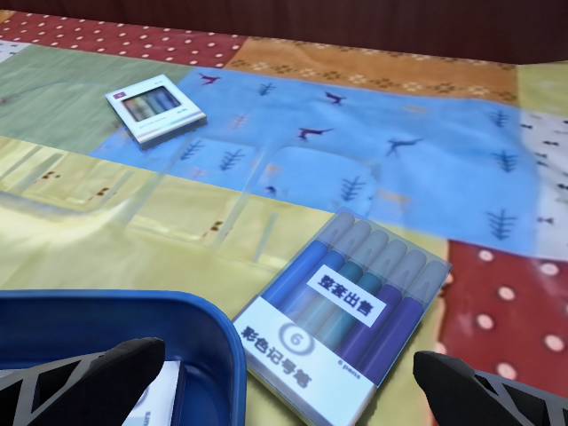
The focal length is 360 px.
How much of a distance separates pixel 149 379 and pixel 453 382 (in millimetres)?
84

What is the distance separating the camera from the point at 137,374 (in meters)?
0.10

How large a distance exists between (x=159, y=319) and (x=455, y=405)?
0.16 m

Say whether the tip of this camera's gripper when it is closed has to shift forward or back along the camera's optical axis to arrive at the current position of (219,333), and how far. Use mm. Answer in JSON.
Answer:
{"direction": "forward", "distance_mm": 76}

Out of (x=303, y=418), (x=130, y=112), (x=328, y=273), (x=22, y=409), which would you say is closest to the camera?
(x=22, y=409)

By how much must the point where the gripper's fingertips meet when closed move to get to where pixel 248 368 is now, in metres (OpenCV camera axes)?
(-0.021, 0.045, 0.111)

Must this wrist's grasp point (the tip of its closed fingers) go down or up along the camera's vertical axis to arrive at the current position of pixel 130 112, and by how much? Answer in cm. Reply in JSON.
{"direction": "up", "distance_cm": 16.5}

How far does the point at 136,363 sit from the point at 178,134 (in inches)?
12.92

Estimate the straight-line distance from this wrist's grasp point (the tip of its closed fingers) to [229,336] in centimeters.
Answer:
7.2

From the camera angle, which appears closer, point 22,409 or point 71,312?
point 22,409

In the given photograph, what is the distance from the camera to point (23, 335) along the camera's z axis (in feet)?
0.72

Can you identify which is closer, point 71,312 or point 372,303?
point 71,312

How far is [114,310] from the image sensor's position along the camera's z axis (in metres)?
0.20

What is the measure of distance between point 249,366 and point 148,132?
0.27 metres

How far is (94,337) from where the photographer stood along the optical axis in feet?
0.72

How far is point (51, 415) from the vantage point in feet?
0.22

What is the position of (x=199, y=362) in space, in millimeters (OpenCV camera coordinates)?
(-52, 91, 222)

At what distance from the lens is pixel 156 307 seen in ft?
0.65

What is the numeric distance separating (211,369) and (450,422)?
0.513 ft

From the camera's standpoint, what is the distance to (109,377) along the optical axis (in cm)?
8.7

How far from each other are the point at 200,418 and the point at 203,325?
2.32 inches

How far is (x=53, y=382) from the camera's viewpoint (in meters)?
0.08

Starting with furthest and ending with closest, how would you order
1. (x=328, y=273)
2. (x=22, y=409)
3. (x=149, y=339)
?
1. (x=328, y=273)
2. (x=149, y=339)
3. (x=22, y=409)

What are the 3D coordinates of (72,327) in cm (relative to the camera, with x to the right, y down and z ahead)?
(-12.5, 6.8, 21.4)

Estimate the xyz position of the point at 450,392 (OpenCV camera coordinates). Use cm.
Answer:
(4.3, 4.6, 9.3)

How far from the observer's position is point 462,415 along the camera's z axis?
3.41 inches

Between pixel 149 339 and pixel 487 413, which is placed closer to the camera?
pixel 487 413
